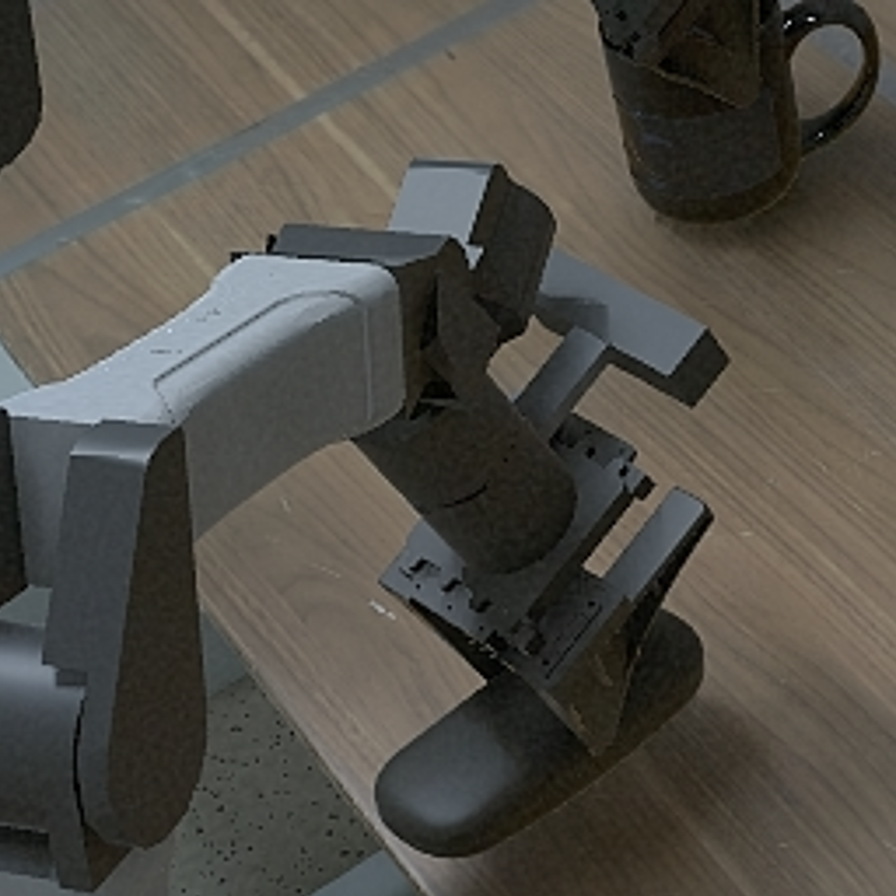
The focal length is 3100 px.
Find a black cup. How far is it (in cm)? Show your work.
Location: (663, 124)
Edge pixels: (619, 125), (871, 98)
Size in pixels = sqrt((871 - 619)**2 + (125 - 98)**2) = 253 px
Actual size ~ 12.9 cm
Depth = focal length * actual size / size in pixels = 3100 * 12.9 / 253 = 158.1 cm
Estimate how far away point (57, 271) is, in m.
1.690
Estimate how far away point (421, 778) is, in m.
1.298
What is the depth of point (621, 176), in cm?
164.6
